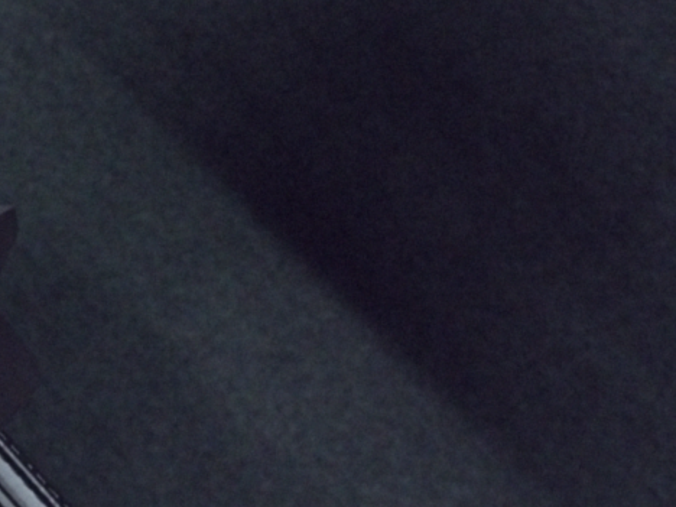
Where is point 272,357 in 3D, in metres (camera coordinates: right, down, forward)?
(-0.080, 0.127, 0.961)

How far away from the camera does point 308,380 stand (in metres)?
0.953

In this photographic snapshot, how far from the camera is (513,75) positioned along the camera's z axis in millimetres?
1001

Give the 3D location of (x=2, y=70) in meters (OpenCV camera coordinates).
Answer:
(-0.438, -0.240, 1.049)

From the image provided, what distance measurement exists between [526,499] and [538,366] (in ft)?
0.513

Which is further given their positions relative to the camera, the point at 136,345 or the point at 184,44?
the point at 184,44

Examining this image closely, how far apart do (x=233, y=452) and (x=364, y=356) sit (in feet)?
0.637

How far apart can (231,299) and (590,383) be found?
1.475ft

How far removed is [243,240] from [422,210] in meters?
0.228

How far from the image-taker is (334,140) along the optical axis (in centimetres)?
100.2

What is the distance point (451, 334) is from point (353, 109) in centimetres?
31.5

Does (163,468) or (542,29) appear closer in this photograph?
(163,468)

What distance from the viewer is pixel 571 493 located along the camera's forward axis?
90.9cm

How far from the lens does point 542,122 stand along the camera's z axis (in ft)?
3.241

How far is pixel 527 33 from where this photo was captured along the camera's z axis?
1.009 m

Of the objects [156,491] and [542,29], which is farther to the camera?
[542,29]

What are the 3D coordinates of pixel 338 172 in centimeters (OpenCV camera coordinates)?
(0.1, -10.3, 99.5)

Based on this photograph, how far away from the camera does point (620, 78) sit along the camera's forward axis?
991 mm

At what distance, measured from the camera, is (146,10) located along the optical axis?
1.050 meters

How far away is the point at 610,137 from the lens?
978 mm

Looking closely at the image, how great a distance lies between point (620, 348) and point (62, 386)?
68.0 cm
